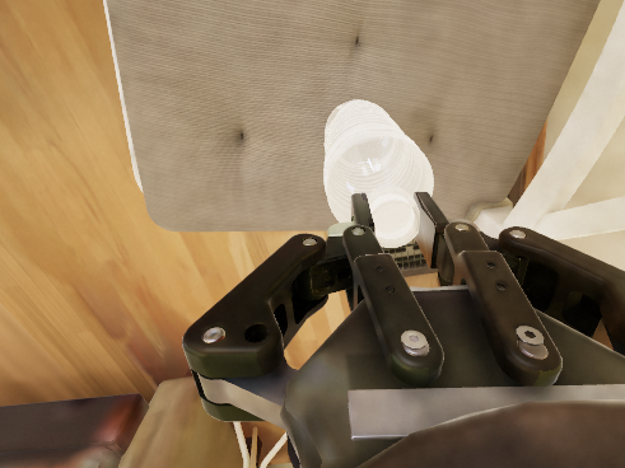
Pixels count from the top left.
Prompt: Hey, which is nearer the camera, point (204, 118) or point (143, 429)?
Response: Point (204, 118), I think.

Prompt: Hey, which is nearer the camera, point (523, 326) or point (369, 27)?
Response: Point (523, 326), I think.

Prompt: Hey, which is nearer the camera, point (307, 302) or point (158, 424)?
Response: Point (307, 302), I think.

Prompt: Give the 3D distance separating point (523, 326) and point (307, 302). Round it.
Response: Just about 7cm.

Prompt: Along the viewing direction, how far away is point (149, 366)? Round it.
Response: 129cm or so.

Prompt: what's the real distance point (158, 424) to point (149, 366)
Round it.
Response: They're about 33cm apart.

